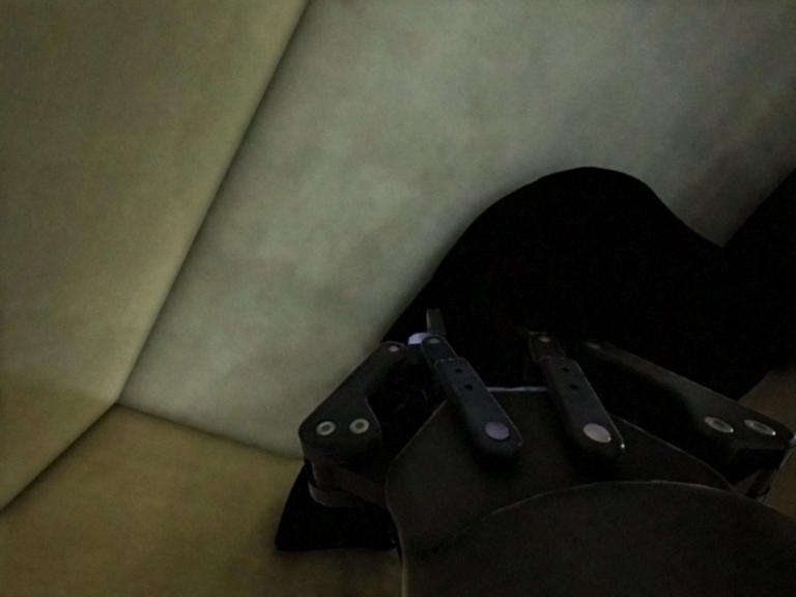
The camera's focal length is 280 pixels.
How far must you still advance to be level with the surface at (634, 211) in centimetres?
1.0 cm
Looking at the wrist camera feed, what's the up/down separation between the surface at (640, 212) and the gripper's pointing line?
[A] 6.5 cm up
[B] 6.5 cm down
[A] 6.5 cm up
how far to the surface at (764, 236) from gripper tips in each direction
[A] 23.9 cm left, 4.3 cm down, 7.3 cm forward
[B] 23.9 cm left, 4.3 cm up, 7.3 cm forward
[C] 23.9 cm right, 4.3 cm down, 7.3 cm forward
[D] 23.9 cm right, 4.3 cm up, 7.3 cm forward
[D] 23.9 cm right, 4.3 cm up, 7.3 cm forward
In the gripper frame, how far must I translate up or down so I'm aligned with the surface at (634, 211)?
[A] 6.5 cm down
[B] 6.5 cm up
[B] 6.5 cm up
How far should the hand move laterally to line up with the surface at (634, 211)?
[A] 8.9 cm left
[B] 8.9 cm right
[B] 8.9 cm right
How far ahead of your fingertips is the surface at (640, 212), counting only the way the gripper faces in centimetres?
0.9 cm
Operator check: the surface at (640, 212) left or right of TCP?
[A] left
[B] right
[B] right
